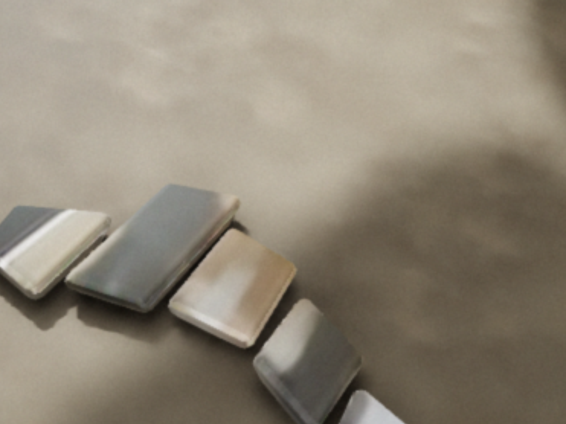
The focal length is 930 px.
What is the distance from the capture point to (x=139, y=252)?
20.3 cm

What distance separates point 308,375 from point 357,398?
0.011 metres

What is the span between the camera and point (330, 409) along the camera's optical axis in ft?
0.613

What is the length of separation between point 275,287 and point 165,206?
0.031m

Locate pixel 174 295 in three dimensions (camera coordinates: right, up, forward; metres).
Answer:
(-0.023, -0.018, 0.201)

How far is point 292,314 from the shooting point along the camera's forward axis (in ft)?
0.642

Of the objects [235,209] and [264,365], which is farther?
[235,209]

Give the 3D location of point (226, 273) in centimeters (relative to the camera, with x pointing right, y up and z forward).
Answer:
(-1.2, -1.3, 20.3)

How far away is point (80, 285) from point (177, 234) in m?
0.023

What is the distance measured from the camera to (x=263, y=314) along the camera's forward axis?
0.199 meters

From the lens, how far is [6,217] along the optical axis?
20.7 centimetres

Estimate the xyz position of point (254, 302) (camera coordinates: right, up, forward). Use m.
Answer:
(-0.006, -0.019, 0.200)

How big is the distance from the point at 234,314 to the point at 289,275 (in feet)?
0.050

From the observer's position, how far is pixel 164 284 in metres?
0.200

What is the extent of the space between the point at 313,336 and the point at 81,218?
0.189ft

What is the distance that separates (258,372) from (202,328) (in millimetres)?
18

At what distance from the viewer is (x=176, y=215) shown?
0.684 ft

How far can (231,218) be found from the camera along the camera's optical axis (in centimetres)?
21.3

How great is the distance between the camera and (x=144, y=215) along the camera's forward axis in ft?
0.682
